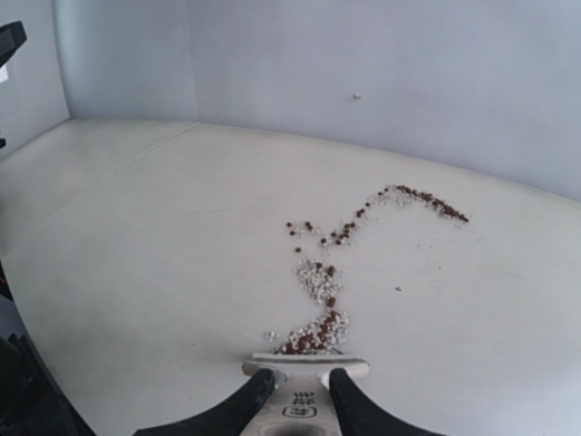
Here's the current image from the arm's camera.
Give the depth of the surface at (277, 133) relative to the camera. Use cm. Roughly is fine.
Somewhere near 70 centimeters.
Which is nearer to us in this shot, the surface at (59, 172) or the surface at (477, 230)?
the surface at (477, 230)
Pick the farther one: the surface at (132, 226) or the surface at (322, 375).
The surface at (132, 226) is more distant.
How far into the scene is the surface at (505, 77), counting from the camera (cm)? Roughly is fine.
Somewhere near 36 centimeters.
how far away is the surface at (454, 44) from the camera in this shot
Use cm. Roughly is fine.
Roughly 38 centimeters from the viewpoint.
